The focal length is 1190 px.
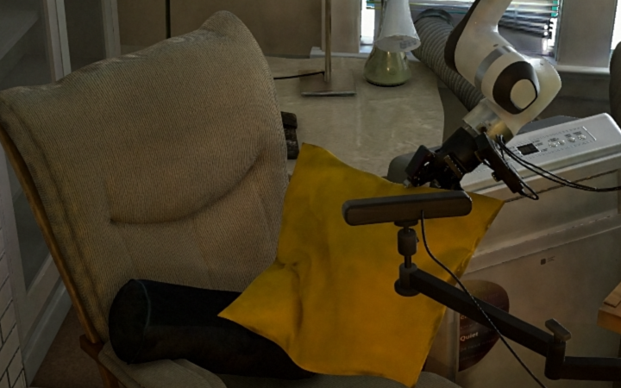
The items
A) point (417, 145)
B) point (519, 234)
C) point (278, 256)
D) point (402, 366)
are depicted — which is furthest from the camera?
point (417, 145)

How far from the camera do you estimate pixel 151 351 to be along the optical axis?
2.17 meters

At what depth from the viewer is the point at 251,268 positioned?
97.55 inches

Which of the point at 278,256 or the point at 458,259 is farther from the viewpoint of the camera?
the point at 278,256

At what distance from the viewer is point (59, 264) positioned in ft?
7.41

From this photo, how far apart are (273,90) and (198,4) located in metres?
1.19

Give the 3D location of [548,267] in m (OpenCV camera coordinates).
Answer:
(0.491, 0.152, 2.445)

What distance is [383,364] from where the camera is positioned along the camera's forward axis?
6.476 feet

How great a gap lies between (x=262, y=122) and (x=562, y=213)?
64.1cm

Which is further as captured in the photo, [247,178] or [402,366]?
[247,178]

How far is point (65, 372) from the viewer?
3094 millimetres

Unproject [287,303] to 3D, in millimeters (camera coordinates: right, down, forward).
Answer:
(-40, 193, 2082)

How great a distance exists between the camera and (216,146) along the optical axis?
2389mm

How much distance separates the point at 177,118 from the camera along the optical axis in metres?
2.34

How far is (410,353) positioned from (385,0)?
1295 mm

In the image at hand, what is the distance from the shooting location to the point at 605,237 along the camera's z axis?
2.49 metres

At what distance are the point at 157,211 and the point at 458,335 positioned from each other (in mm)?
656
